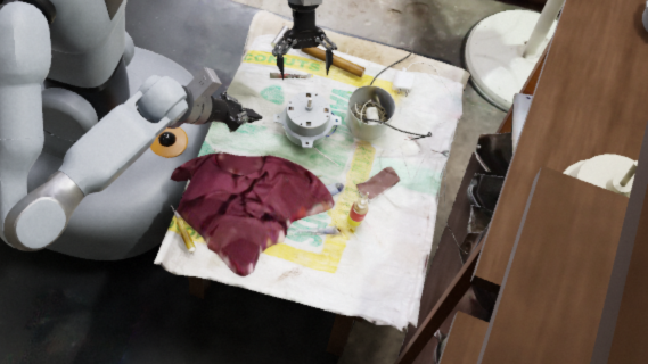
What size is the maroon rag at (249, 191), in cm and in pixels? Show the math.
Physical size: about 26.3 cm
Edge pixels: (198, 233), (288, 160)
Apparent size = sqrt((288 - 198)^2 + (233 - 160)^2) = 116 px
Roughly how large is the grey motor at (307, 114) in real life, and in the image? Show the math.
Physical size: about 10.1 cm
Edge pixels: (285, 114), (330, 114)
Apparent size = 330 - 285 = 45 px
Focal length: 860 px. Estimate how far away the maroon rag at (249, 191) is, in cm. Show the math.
Distance = focal length * physical size / apparent size = 860 * 26.3 / 116 = 195.0 cm
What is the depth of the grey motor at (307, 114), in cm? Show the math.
Distance = focal length * physical size / apparent size = 860 * 10.1 / 45 = 193.0 cm
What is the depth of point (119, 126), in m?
1.641
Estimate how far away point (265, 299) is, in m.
2.175
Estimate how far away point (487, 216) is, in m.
2.045
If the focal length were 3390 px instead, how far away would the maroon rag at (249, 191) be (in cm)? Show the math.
Distance = focal length * physical size / apparent size = 3390 * 26.3 / 116 = 768.6 cm
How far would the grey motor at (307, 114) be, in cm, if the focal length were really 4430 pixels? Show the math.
Distance = focal length * physical size / apparent size = 4430 * 10.1 / 45 = 994.3 cm
